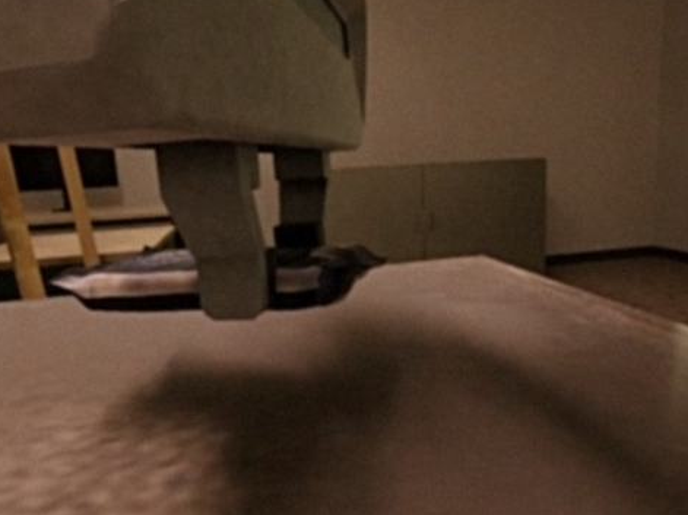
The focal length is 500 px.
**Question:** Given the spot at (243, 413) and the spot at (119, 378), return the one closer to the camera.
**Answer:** spot at (243, 413)

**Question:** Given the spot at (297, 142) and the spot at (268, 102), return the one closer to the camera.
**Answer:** spot at (268, 102)

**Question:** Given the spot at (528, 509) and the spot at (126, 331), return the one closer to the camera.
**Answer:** spot at (528, 509)

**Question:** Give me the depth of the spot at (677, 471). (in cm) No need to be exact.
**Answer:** 13

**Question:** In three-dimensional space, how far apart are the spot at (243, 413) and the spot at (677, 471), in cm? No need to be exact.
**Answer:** 12

